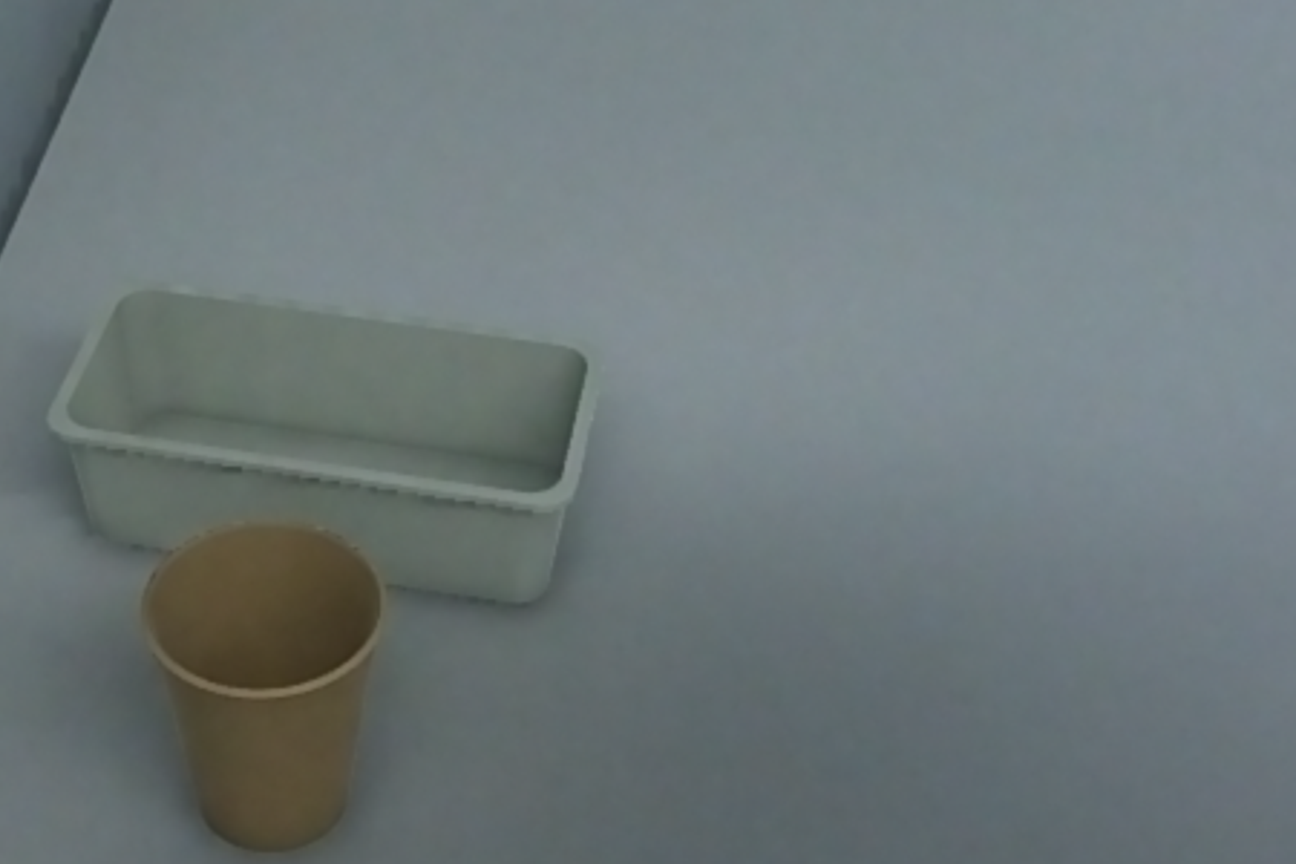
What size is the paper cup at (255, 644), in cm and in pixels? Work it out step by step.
Actual size ≈ 10.6 cm
Edge pixels: (217, 835), (281, 521)
Apparent size = sqrt((281 - 217)^2 + (835 - 521)^2) = 320 px
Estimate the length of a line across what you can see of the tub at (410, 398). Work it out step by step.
Actual size ≈ 19.4 cm
Edge pixels: (57, 395), (578, 475)
Apparent size = sqrt((578 - 57)^2 + (475 - 395)^2) = 527 px
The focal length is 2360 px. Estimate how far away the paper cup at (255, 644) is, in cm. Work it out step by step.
Distance = focal length * actual size / apparent size = 2360 * 10.6 / 320 = 78.2 cm
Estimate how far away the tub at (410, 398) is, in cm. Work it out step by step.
Distance = focal length * actual size / apparent size = 2360 * 19.4 / 527 = 86.9 cm
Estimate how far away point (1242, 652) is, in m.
0.849
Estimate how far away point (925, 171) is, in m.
1.085
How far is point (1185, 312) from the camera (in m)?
1.002
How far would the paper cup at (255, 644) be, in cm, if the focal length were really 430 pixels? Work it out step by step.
Distance = focal length * actual size / apparent size = 430 * 10.6 / 320 = 14.2 cm
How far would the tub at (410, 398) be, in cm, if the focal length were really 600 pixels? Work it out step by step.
Distance = focal length * actual size / apparent size = 600 * 19.4 / 527 = 22.1 cm
